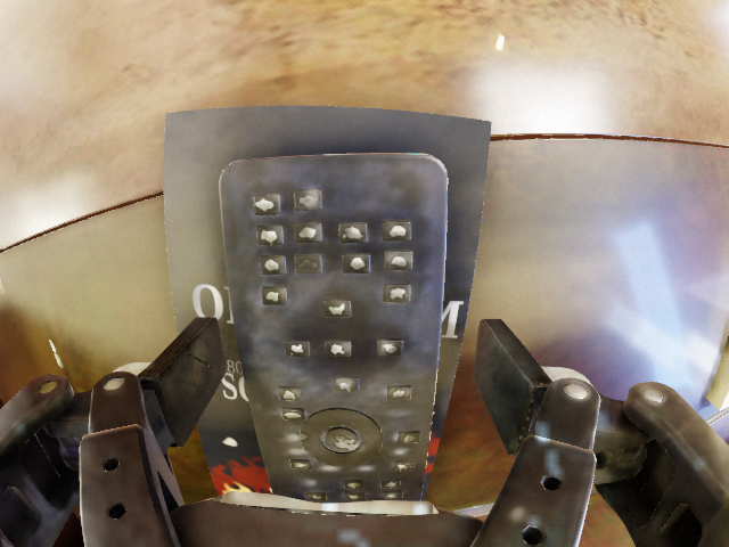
* **the remote control at <309, 303> camera distance:** 0.090 m
* **relative depth the spot at pixel <682, 377> wrt the spot at pixel <589, 185>:** 0.032 m
* **closest between the spot at pixel <485, 293> and the spot at pixel <334, 440>:** The spot at pixel <334, 440>
* **Euclidean distance the remote control at <309, 303> to the spot at pixel <589, 185>:** 0.132 m
* **measured distance the spot at pixel <513, 127> to the spot at pixel <334, 440>:** 0.136 m
